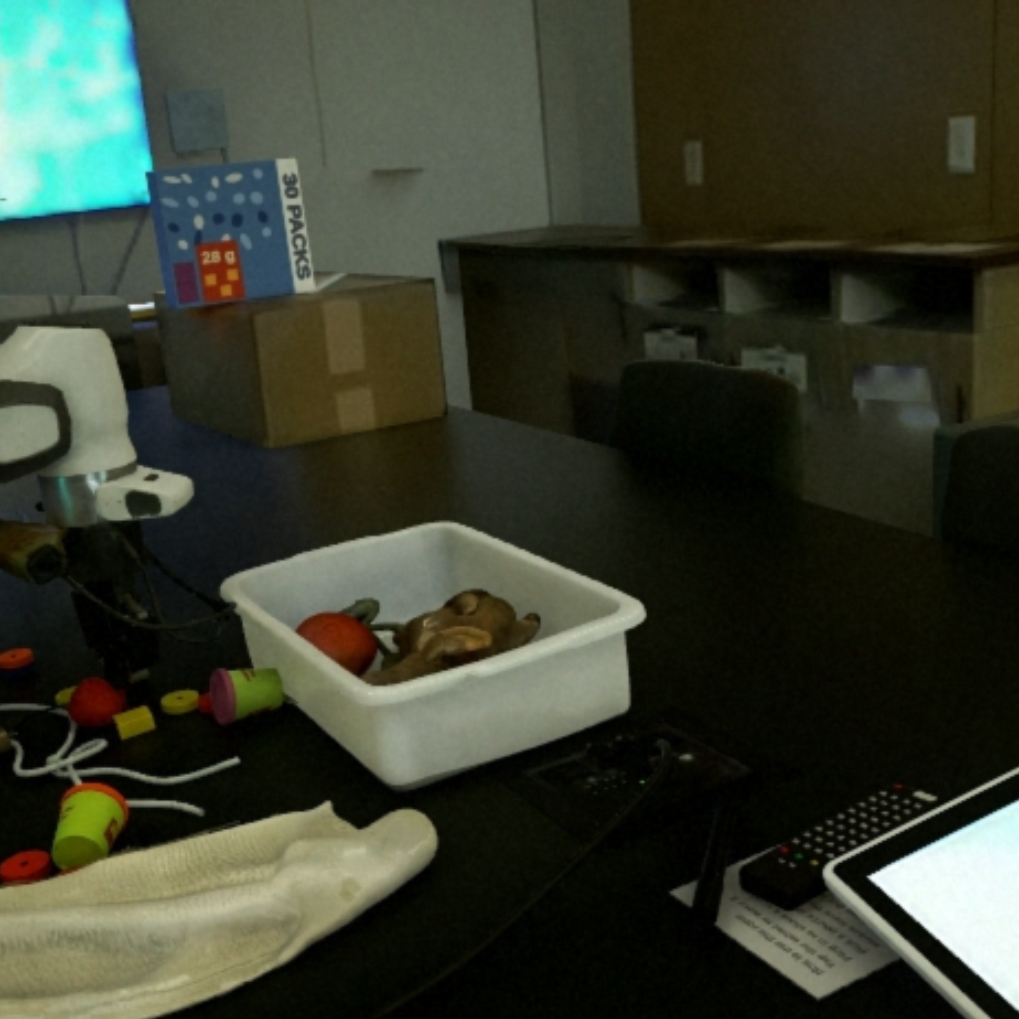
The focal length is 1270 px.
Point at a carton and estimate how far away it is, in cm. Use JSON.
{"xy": [360, 329], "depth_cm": 233.8}
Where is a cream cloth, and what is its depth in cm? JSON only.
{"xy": [45, 967], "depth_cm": 76.8}
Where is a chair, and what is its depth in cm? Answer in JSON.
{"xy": [717, 422], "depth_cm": 183.2}
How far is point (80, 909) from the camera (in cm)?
78.5
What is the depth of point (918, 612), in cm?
125.9
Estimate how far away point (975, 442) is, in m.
1.434
